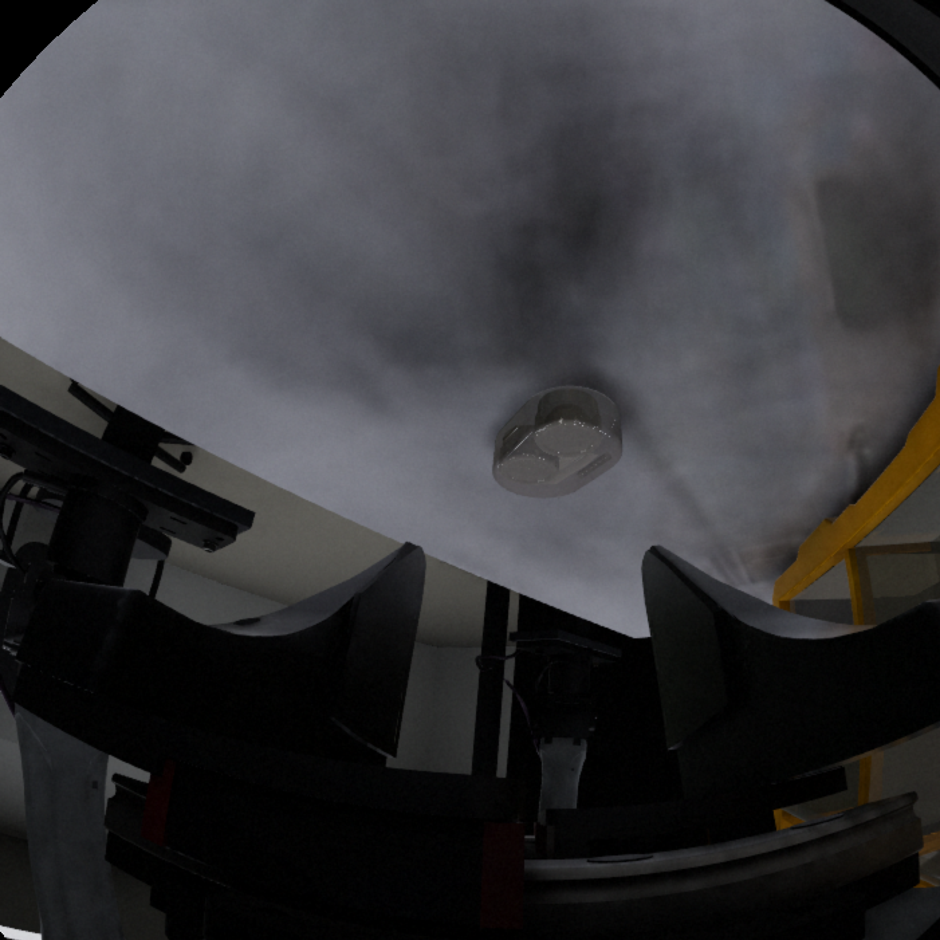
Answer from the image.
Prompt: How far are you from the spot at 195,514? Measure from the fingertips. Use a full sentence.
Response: Measured from the fingertips, the spot at 195,514 is 24.5 centimetres away.

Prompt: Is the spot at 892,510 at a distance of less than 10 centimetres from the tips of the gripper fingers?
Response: No.

